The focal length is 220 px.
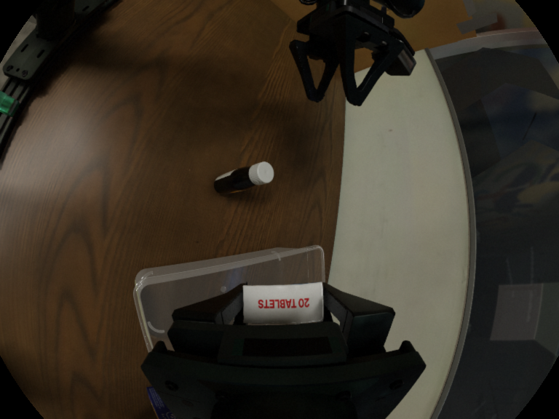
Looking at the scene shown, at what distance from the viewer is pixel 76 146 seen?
19.7 cm

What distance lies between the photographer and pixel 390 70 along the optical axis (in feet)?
0.67

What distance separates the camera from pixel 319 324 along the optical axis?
0.08m

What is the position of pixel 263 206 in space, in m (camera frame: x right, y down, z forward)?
(-0.031, -0.006, 0.429)

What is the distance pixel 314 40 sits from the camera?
0.20m

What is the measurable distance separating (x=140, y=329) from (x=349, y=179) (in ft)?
2.07

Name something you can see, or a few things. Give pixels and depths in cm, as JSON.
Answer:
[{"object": "white box", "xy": [261, 310], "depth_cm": 12.2}, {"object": "dark bottle", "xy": [236, 184], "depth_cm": 30.8}]

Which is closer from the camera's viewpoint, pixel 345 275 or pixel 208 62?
pixel 208 62

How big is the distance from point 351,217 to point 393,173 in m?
0.17

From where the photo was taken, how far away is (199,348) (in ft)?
0.24

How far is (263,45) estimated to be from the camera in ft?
1.48

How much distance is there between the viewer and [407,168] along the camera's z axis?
0.50 metres

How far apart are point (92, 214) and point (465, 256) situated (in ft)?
2.19

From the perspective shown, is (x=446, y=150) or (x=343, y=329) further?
(x=446, y=150)

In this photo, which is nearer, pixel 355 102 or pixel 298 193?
pixel 355 102

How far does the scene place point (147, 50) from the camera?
258 mm

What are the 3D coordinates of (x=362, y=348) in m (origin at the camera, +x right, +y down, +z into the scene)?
(0.039, 0.065, 0.082)

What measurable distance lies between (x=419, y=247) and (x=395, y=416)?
42.6cm
